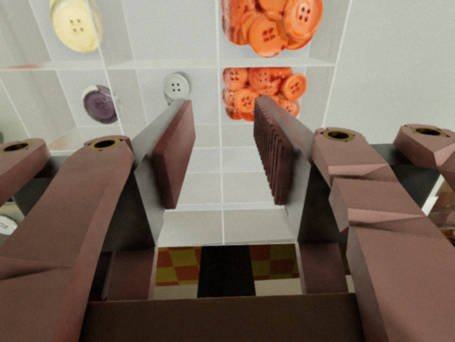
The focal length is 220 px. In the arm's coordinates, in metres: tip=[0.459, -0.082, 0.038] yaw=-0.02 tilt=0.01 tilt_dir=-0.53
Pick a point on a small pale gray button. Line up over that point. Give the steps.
Small pale gray button: pixel (172, 82)
Where the gripper would land: (222, 95)
Error right in the image ~ -0.033 m
Error up in the image ~ 0.009 m
Image right, in the arm's axes = (cos(yaw), sin(yaw)) = (cos(-0.02), sin(-0.02)) = (1.000, -0.020)
Image up, in the arm's axes = (-sin(yaw), cos(yaw)) = (0.020, 1.000)
Move = error right * image right + error up * image up = -0.033 * (1.000, -0.020) + 0.009 * (0.020, 1.000) = (-0.033, 0.010) m
New position = tip + move = (0.459, -0.082) + (-0.033, 0.010) = (0.426, -0.072) m
Length of the move = sqrt((-0.033)**2 + 0.010**2) = 0.034 m
Lined up already (within 0.02 m)? 0.034 >= 0.02, so no
